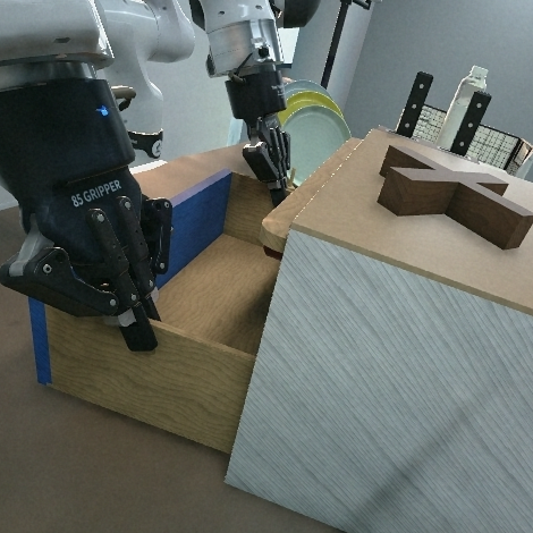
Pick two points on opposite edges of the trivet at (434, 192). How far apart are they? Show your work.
Actual size ≈ 13.0 cm
Edges: (378, 174), (532, 224)
Apparent size = √((532 - 378)² + (224 - 174)²) = 162 px
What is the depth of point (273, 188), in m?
0.59
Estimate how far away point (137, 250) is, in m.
0.27
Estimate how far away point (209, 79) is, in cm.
195.7
